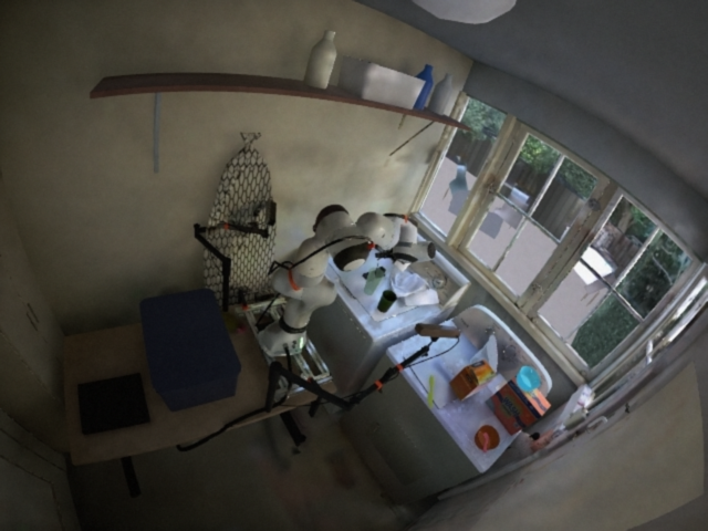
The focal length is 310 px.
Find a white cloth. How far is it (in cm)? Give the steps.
Position in the image: (422, 294)
Endpoints: (389, 286), (428, 286)
Span in pixels = 428 - 389 = 39 px
True span ≈ 22.2 cm
Distance from the camera = focal length × true span / span in pixels = 310 × 22.2 / 39 = 176.5 cm
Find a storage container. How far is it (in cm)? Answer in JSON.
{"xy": [351, 76], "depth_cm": 110.2}
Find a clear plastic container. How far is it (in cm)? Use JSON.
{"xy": [487, 352], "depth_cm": 139.0}
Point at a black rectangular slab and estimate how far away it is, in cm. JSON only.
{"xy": [126, 392], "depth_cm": 90.9}
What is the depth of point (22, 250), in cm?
75.9
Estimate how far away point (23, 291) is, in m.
0.735
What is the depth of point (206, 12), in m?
0.734
